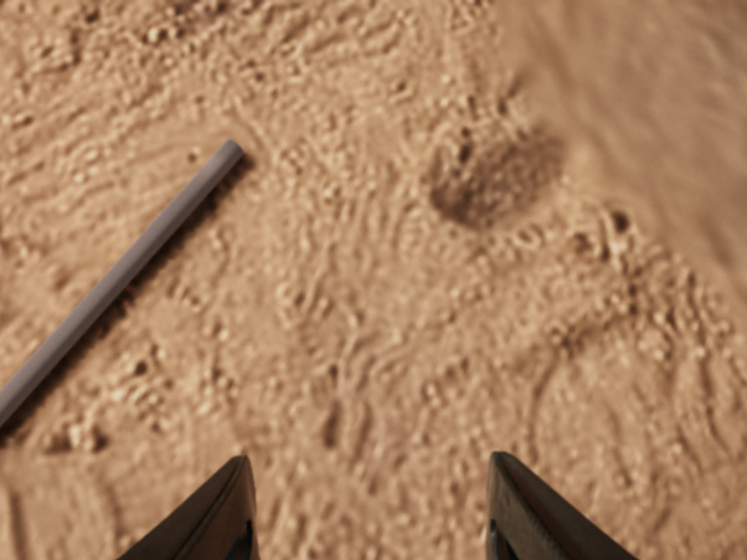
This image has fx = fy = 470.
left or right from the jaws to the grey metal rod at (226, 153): Left
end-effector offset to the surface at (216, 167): Left 6.9 centimetres; up 3.6 centimetres; forward 15.6 centimetres
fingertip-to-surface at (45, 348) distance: 17.4 centimetres
